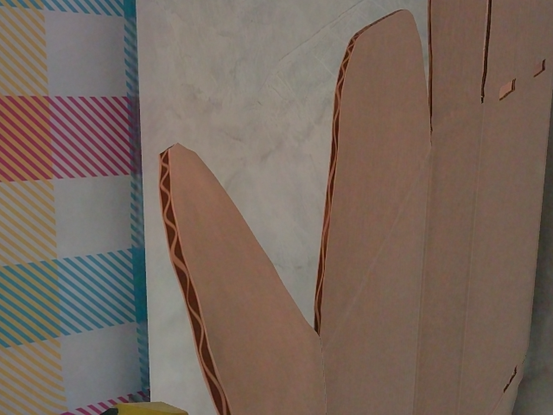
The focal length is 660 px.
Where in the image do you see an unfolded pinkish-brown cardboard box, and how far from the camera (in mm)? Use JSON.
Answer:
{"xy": [390, 326], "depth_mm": 137}

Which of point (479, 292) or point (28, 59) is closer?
point (479, 292)

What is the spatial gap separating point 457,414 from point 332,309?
17.5 cm

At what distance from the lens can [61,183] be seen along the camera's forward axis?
717mm

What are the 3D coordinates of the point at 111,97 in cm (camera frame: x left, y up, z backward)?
(18.4, 12.3, -73.9)

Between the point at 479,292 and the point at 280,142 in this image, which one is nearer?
the point at 479,292

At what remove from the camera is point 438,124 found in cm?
17.3

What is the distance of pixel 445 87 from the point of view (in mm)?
173

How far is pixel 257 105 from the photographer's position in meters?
0.51

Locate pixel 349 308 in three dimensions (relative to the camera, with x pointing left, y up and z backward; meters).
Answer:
(-0.011, -0.015, -0.098)

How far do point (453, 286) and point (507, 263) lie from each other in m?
0.07

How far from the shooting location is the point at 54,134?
706 millimetres

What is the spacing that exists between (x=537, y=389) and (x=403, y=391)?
193mm

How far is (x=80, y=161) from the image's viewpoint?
72.6 centimetres

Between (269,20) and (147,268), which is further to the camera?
(147,268)

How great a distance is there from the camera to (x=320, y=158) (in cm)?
45.4

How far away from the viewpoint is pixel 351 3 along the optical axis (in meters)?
0.41

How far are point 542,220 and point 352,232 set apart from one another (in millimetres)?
252
